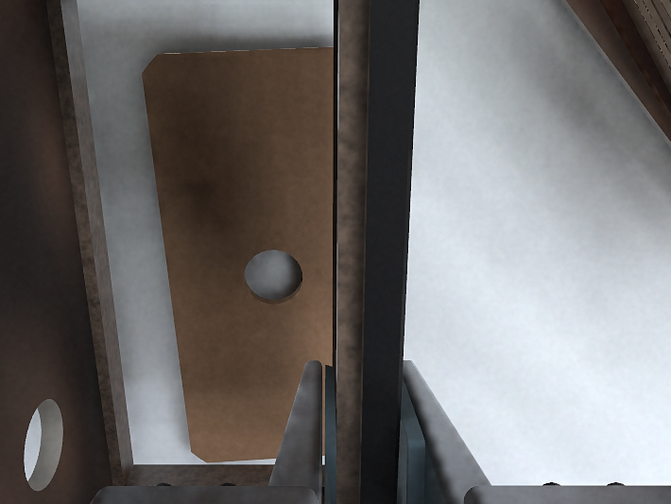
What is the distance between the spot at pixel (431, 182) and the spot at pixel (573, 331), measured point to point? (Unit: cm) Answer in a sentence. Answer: I'd say 10.4 centimetres.
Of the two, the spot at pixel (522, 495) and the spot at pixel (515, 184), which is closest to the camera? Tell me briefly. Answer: The spot at pixel (522, 495).
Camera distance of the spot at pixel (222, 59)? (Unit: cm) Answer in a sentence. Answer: It's 25.1 centimetres away.
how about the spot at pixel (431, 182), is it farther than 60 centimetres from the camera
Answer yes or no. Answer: no
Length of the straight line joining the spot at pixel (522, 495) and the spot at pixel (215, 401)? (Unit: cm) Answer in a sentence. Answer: That's roughly 24.5 centimetres.
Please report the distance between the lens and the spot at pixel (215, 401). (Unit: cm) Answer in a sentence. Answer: I'd say 30.4 centimetres.
